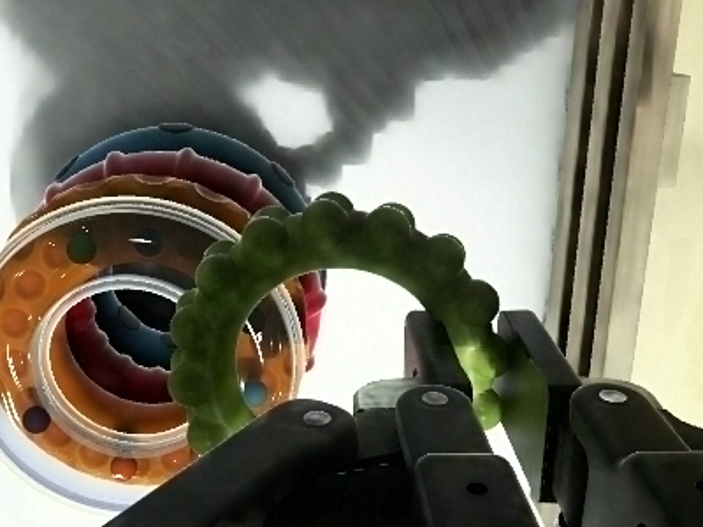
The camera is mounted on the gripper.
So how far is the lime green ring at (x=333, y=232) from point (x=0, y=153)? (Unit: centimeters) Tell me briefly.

About 16.5 cm.

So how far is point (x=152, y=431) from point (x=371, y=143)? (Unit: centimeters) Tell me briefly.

About 11.9 cm.

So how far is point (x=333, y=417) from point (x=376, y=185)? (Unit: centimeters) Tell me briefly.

About 17.0 cm.

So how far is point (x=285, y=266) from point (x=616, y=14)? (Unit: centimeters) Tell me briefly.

About 14.0 cm.

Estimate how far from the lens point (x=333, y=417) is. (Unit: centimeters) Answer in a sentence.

The depth is 12.2 cm.

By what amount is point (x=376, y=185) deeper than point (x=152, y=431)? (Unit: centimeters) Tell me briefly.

6.1 cm more distance.

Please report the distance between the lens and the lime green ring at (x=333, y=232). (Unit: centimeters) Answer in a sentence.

The lime green ring at (x=333, y=232) sits about 15.3 cm away.

